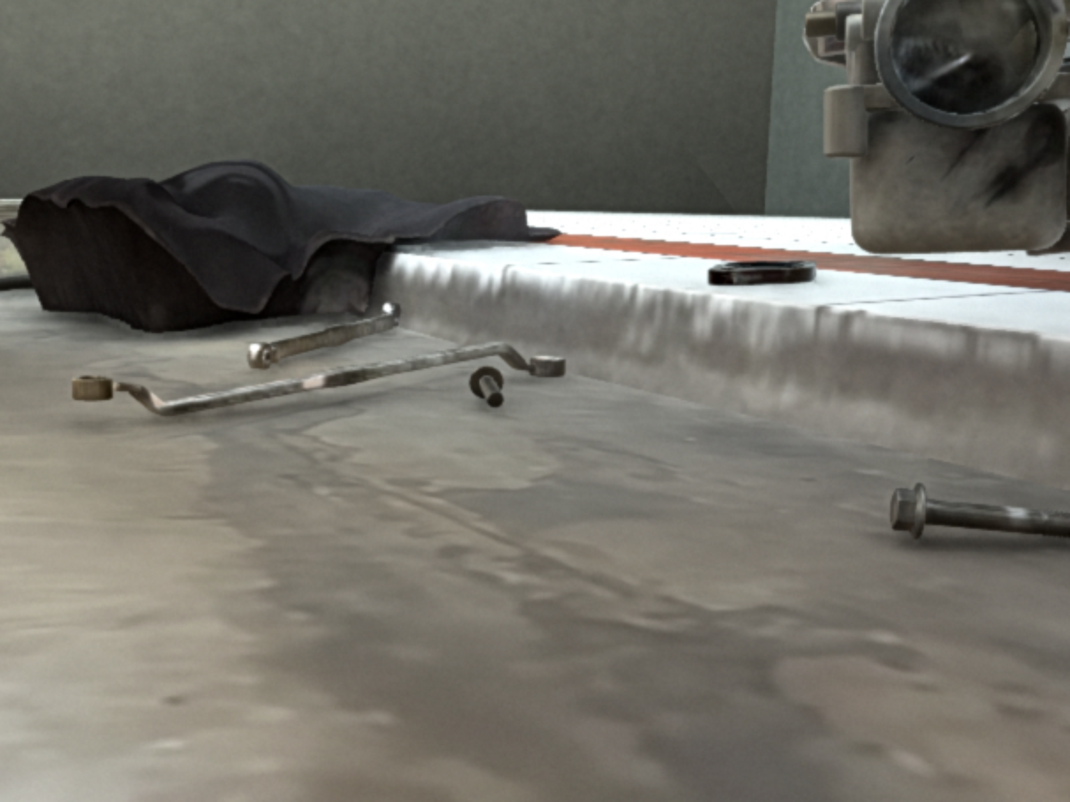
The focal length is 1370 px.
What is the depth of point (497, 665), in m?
0.220
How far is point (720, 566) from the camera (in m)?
0.275
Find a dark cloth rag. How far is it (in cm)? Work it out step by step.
Position in the image: (219, 228)
Endpoints: (24, 265), (525, 210)
Size in pixels = √((525 − 24)² + (265 − 210)²) = 504 px
True size ≈ 27.7 cm
Distance from the camera = focal length × true size / size in pixels = 1370 × 27.7 / 504 = 75.3 cm
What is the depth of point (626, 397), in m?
0.487
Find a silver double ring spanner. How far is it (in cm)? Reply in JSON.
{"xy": [265, 358], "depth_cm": 56.4}
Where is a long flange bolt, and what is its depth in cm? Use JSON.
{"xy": [913, 517], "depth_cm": 28.7}
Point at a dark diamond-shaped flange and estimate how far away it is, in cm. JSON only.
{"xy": [728, 274], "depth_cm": 48.7}
